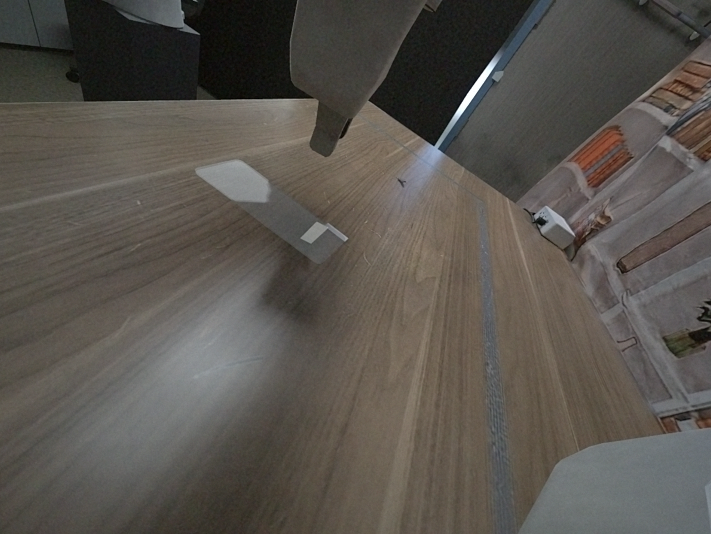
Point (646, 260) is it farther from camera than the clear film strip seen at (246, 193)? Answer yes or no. Yes
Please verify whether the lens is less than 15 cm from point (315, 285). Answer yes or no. No
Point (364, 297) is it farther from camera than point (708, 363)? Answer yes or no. No
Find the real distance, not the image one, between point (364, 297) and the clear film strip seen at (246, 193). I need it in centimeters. 15.5
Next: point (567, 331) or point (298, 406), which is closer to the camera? point (298, 406)
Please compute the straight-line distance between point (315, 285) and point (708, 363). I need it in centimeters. 51.8
